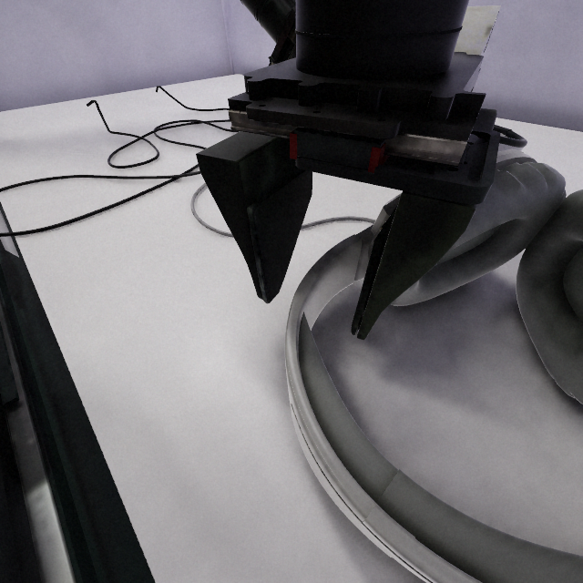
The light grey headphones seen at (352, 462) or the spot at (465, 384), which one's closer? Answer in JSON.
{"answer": "light grey headphones seen at (352, 462)"}
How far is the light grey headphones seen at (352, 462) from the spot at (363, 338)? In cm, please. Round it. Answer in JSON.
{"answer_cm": 5}
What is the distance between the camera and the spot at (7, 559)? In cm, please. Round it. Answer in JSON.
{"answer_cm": 10}
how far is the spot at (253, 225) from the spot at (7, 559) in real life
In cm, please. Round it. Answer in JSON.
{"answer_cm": 15}
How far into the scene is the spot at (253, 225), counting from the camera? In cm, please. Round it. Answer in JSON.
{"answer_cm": 12}
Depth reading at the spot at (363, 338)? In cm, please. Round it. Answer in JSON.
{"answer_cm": 14}
